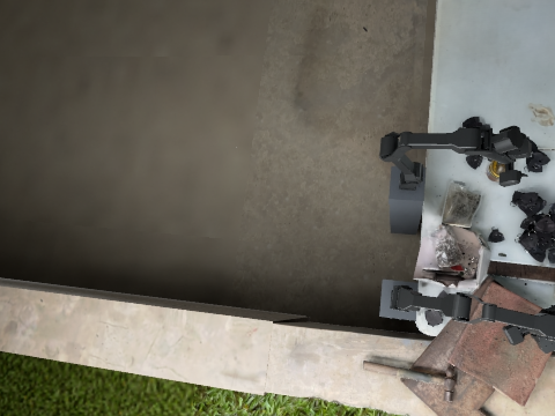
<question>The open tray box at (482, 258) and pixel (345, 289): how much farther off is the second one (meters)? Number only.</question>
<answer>0.9</answer>
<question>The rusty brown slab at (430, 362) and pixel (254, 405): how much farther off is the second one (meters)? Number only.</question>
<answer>1.0</answer>
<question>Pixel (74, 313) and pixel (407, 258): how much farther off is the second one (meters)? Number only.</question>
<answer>0.4</answer>
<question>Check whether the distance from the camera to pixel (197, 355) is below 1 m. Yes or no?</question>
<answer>no</answer>
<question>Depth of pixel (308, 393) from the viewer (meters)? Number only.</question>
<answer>1.6</answer>
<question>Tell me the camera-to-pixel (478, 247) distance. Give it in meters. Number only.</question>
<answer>1.6</answer>
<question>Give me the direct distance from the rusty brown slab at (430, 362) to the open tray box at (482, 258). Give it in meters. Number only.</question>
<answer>0.4</answer>
